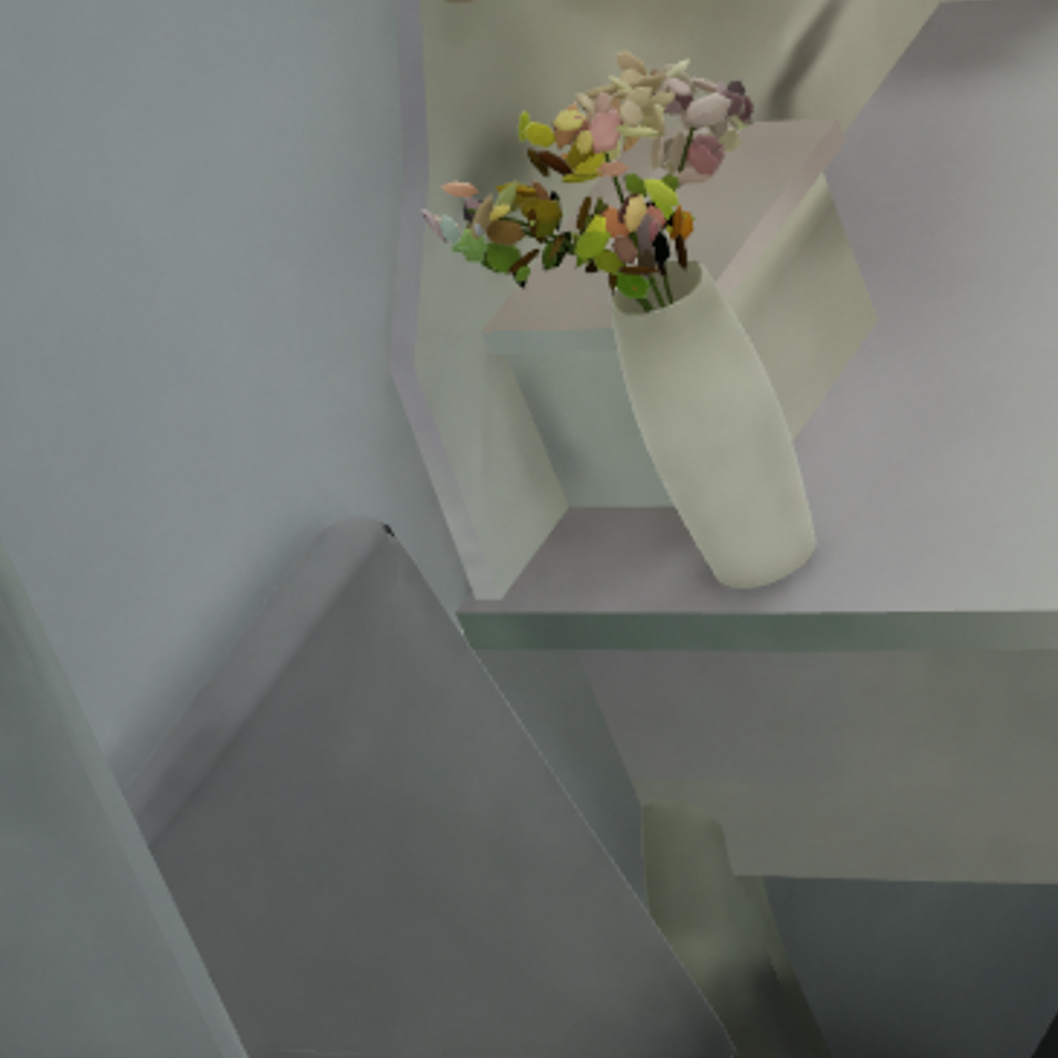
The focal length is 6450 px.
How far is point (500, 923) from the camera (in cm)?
365.6
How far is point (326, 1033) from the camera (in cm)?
351.4
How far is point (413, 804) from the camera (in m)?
3.61
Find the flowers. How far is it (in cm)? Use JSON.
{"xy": [691, 160], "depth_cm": 361.2}
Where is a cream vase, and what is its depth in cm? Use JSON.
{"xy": [688, 375], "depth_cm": 363.9}
